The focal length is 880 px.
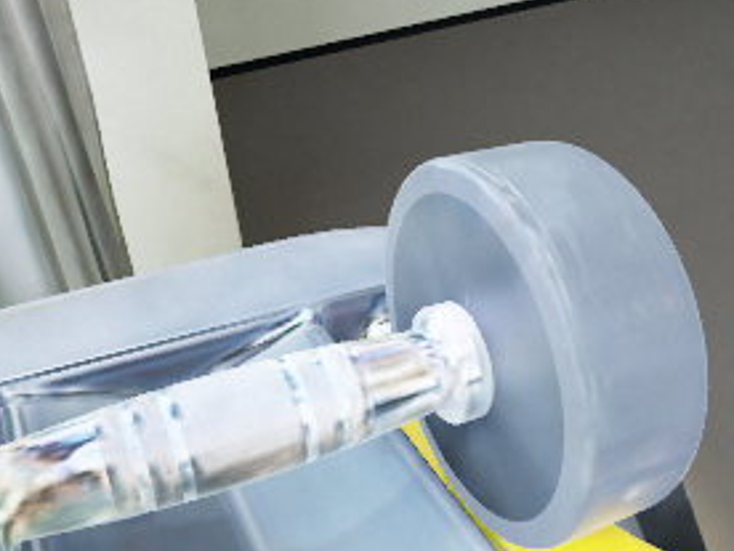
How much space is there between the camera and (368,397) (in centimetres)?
24.9

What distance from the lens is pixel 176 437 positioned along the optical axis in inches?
9.04

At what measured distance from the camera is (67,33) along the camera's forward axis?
0.901m

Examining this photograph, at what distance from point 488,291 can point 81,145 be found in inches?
29.24

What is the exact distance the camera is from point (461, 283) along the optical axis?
26.5 cm

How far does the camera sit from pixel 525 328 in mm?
237

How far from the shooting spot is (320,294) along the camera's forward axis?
0.400m

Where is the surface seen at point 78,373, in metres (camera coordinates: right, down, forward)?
(-0.116, 0.040, 0.350)

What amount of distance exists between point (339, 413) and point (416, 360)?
0.029 m

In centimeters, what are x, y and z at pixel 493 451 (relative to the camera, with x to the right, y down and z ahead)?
(3.9, 5.5, 27.1)

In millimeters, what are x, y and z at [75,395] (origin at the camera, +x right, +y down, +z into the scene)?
(-118, 49, 351)

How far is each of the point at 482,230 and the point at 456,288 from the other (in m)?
0.028

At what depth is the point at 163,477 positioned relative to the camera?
0.749ft

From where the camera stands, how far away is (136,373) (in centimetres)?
36.1

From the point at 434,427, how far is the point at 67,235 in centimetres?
59.7

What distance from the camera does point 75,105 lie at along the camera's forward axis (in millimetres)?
950

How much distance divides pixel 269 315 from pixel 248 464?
5.72 inches

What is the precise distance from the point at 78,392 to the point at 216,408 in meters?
0.140
